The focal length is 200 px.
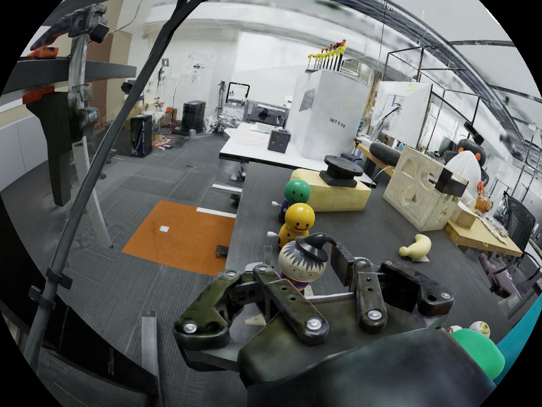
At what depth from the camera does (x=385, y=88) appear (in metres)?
1.085

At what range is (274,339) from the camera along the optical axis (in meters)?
0.064

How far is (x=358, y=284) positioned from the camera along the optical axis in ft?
0.287

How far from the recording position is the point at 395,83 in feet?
3.173

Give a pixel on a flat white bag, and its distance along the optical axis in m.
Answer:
(232, 132), 1.023 m

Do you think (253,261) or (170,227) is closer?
(253,261)

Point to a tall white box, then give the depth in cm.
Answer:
(315, 114), 78.7 cm

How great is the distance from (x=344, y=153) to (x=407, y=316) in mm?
871

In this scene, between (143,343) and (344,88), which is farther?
(344,88)

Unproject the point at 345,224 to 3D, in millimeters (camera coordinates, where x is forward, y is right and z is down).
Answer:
(302, 119, 33)

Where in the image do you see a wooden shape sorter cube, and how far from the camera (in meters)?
[427, 216], 0.320 meters

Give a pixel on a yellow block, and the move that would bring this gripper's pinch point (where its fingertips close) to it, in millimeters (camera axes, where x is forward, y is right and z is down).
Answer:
[327, 185], offset (133, 61, -70)

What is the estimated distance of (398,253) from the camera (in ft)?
0.853

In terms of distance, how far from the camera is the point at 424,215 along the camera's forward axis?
32.8 centimetres

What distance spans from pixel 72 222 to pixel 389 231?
15.27 inches

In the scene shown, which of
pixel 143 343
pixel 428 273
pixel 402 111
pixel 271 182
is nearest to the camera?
pixel 428 273

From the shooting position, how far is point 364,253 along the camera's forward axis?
0.247 m

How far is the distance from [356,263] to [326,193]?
7.70 inches

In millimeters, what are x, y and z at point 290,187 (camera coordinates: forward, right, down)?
(245, 24, -20)

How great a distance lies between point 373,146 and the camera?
2.490 feet

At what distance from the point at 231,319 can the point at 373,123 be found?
5.150 feet
